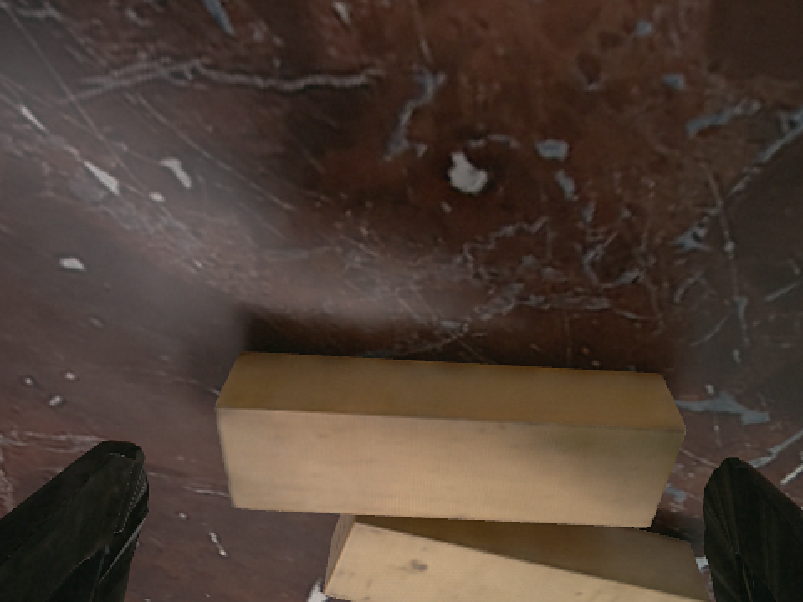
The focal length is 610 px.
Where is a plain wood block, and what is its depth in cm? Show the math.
Position in the image: (317, 402)
Endpoints: (217, 428), (679, 453)
Span in pixels = sqrt((679 - 217)**2 + (453 - 428)**2) = 463 px
Actual span ~ 7.5 cm
Depth = focal length * actual span / span in pixels = 610 * 7.5 / 463 = 9.9 cm
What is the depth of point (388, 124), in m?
0.085
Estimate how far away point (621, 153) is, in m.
0.087
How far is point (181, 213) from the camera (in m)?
0.092
